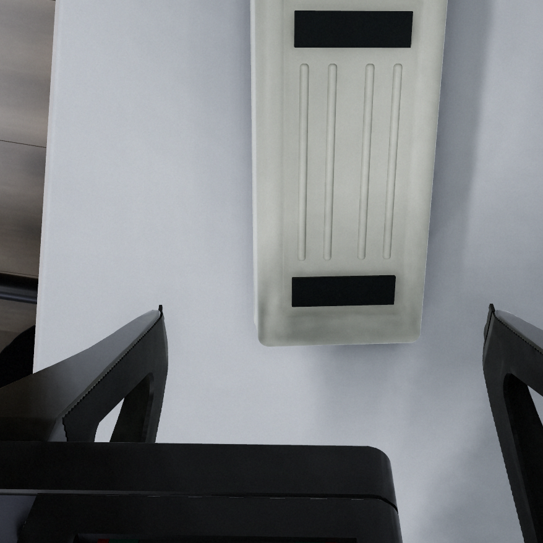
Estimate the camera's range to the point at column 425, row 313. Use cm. approximately 24.6 cm
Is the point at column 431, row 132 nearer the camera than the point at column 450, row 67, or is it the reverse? the point at column 431, row 132
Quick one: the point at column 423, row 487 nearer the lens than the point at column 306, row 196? no
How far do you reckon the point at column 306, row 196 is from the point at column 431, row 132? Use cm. approximately 3.8 cm
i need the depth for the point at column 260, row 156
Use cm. approximately 18.4 cm
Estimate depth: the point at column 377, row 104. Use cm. approximately 18.0 cm
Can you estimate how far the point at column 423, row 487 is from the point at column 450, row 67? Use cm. approximately 16.5 cm
